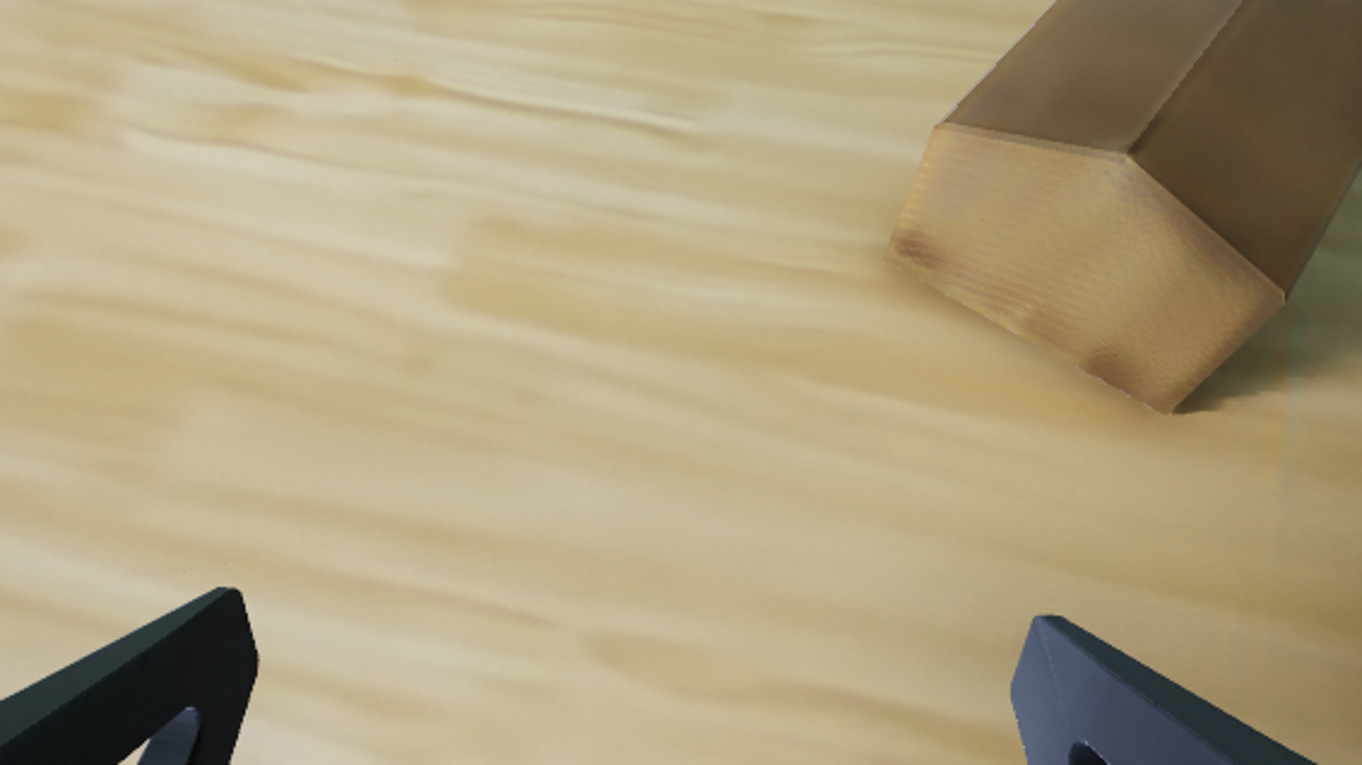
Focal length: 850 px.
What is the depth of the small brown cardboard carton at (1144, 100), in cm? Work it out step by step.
Actual span ≈ 8.5 cm
Edges: (1023, 31), (1337, 210)
Span in pixels = √((1337 - 1023)² + (210 - 31)²) = 361 px
Depth = focal length × actual span / span in pixels = 850 × 8.5 / 361 = 20.0 cm
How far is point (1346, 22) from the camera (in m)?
0.222
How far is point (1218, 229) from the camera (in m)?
0.186
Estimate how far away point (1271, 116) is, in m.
0.202
